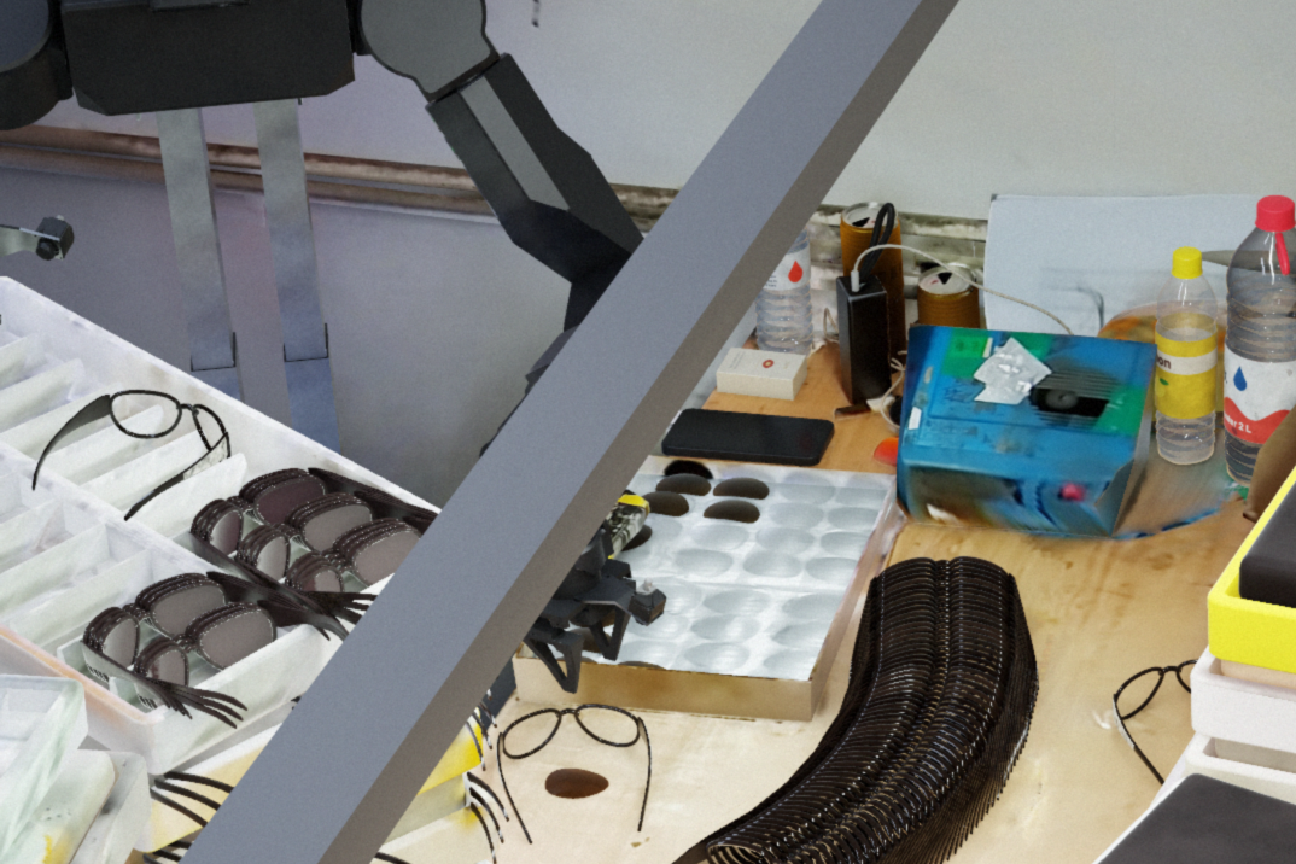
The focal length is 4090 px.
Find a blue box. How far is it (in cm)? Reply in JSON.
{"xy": [1052, 420], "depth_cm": 413.5}
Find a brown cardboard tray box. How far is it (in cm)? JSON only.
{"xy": [599, 683], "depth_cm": 392.0}
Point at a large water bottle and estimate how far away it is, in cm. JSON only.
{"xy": [1257, 307], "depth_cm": 408.2}
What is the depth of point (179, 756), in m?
3.264
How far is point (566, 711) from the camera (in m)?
3.858
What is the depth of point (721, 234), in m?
2.259
